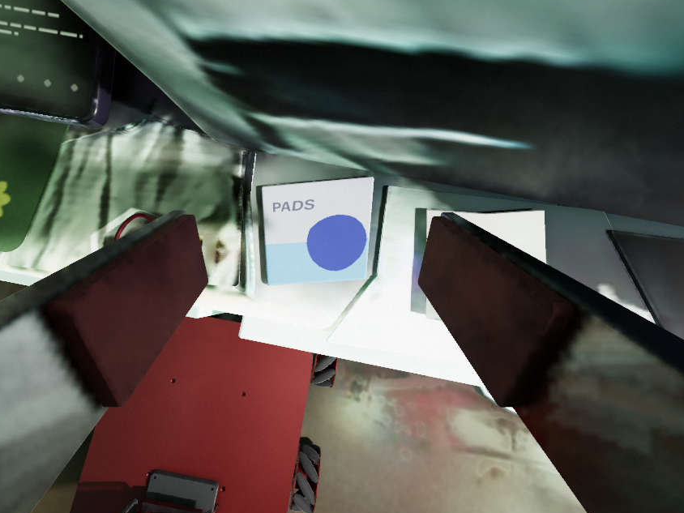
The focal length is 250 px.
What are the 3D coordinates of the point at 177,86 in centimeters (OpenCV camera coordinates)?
(-6.2, -6.3, 8.4)

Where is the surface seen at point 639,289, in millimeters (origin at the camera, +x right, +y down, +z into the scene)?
(143, 16, 144)

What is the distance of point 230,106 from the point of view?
0.092m

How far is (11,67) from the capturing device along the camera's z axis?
104mm

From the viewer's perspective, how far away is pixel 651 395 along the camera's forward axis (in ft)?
0.105

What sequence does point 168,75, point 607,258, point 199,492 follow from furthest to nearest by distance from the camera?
point 199,492
point 607,258
point 168,75

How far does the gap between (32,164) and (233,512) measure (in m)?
0.866

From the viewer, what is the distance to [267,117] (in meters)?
0.097

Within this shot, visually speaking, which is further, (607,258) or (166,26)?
(607,258)

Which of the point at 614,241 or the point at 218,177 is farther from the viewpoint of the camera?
the point at 614,241

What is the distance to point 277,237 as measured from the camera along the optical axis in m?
0.123

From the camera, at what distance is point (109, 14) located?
58mm

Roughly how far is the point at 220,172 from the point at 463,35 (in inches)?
4.48

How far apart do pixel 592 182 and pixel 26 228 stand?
0.266 metres

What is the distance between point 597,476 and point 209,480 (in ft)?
2.889

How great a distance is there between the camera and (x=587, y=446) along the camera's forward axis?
39mm

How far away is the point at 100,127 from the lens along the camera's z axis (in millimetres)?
119

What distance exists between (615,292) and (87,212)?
0.885 feet

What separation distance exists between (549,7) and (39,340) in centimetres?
10.0

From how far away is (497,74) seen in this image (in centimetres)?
6.7

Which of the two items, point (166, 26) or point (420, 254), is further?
point (420, 254)

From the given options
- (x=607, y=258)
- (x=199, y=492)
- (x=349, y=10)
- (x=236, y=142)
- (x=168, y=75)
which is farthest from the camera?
(x=199, y=492)

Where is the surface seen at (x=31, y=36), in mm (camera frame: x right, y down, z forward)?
(-156, -110, 104)
